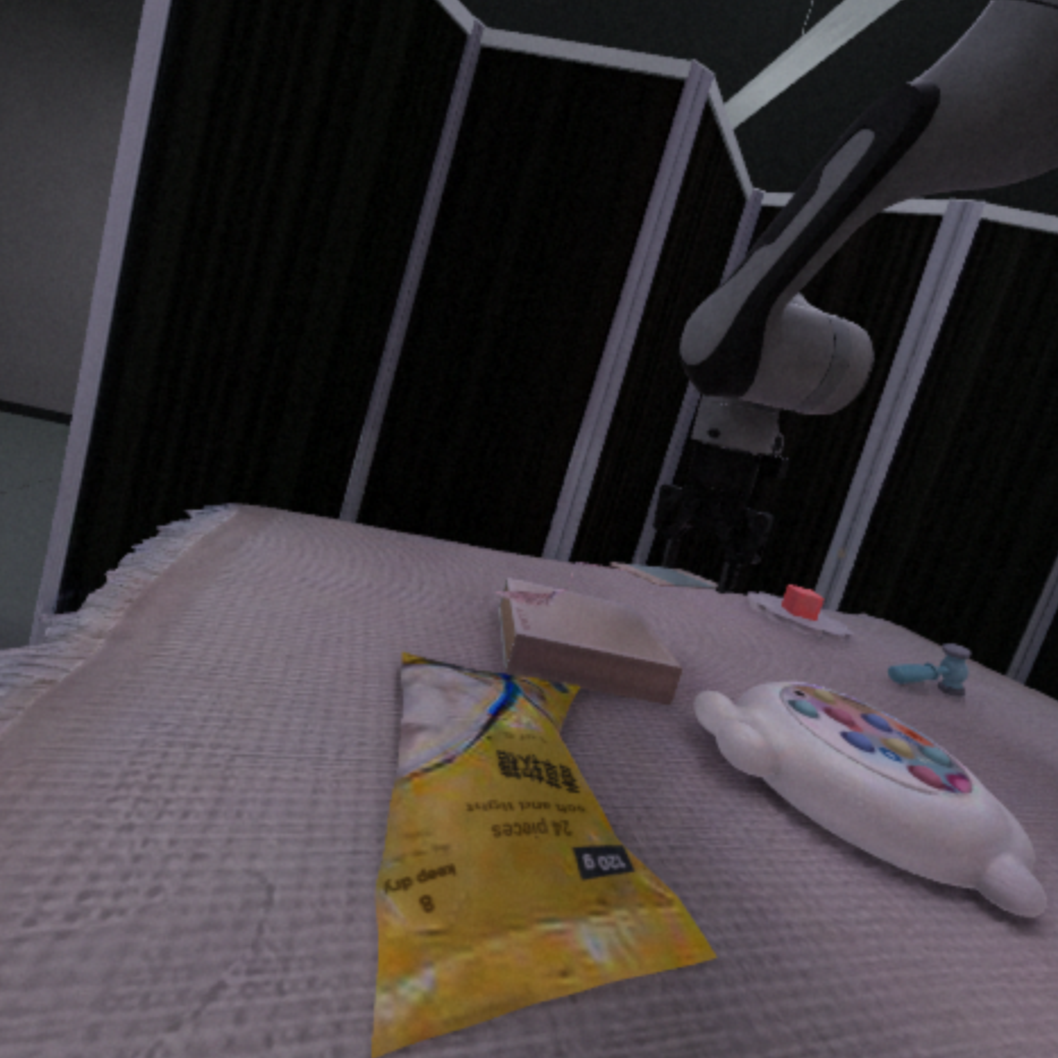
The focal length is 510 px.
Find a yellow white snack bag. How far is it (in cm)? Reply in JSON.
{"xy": [467, 882], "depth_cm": 25.1}
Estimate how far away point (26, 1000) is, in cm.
17.2
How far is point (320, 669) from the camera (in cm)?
40.2
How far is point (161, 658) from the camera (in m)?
0.363
